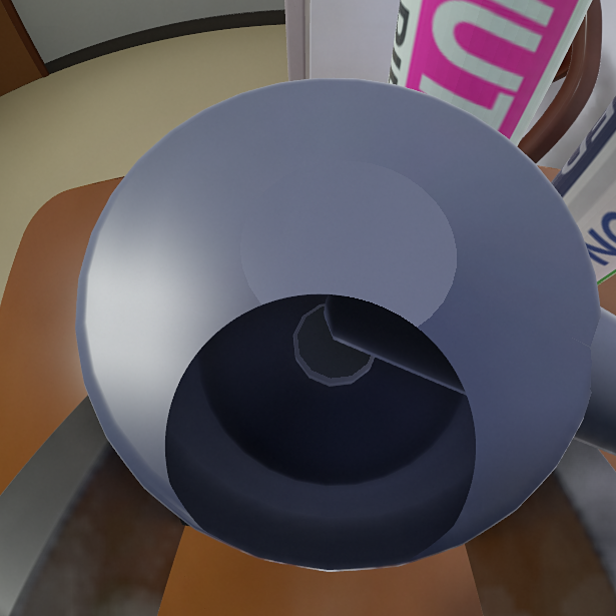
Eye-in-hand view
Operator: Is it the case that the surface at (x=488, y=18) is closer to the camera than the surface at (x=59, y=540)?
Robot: no
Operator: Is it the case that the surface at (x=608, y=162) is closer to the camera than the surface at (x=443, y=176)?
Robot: no
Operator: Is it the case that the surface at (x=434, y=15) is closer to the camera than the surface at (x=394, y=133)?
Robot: no
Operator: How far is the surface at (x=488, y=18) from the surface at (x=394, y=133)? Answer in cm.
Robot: 10.7
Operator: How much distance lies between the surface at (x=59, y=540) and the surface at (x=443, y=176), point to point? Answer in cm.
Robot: 3.8
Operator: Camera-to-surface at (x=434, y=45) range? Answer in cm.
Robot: 9.7
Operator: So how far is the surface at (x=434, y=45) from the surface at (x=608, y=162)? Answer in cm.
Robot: 9.2
